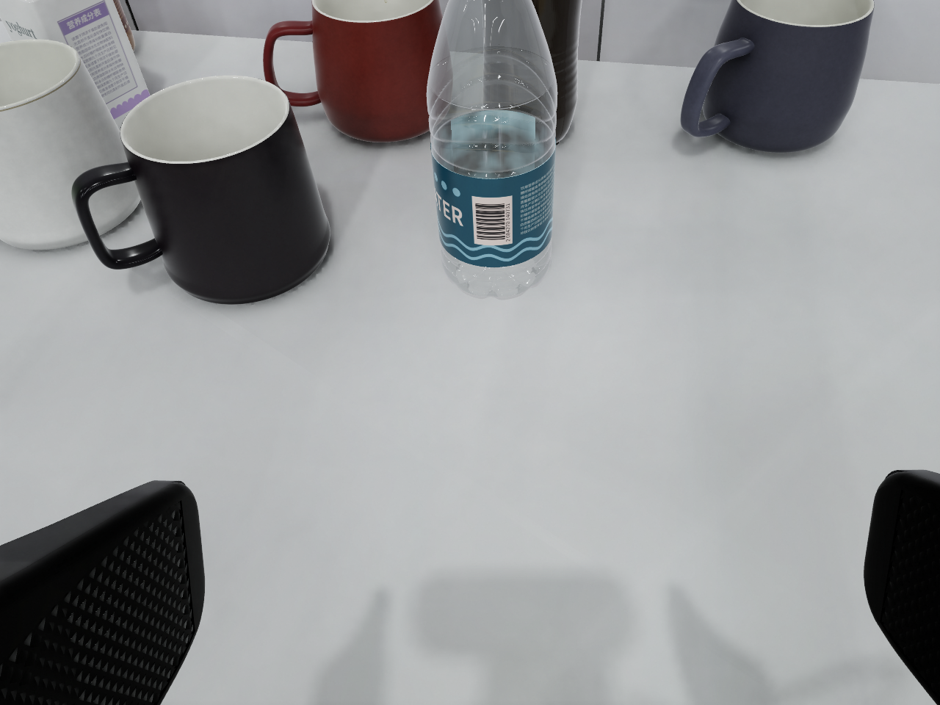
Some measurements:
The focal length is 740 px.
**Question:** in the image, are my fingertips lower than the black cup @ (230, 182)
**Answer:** yes

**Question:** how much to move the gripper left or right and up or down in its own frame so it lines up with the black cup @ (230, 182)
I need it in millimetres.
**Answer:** 123 mm left, 44 mm up

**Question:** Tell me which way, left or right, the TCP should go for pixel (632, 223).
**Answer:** right

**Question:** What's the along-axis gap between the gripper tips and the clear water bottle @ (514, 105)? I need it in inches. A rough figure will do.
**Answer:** 9 in

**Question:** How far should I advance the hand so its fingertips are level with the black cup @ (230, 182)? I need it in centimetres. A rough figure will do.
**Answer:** 26 cm

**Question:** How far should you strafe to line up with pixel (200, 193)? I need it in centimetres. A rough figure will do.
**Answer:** 14 cm left

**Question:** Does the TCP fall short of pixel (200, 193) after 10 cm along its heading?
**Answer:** yes

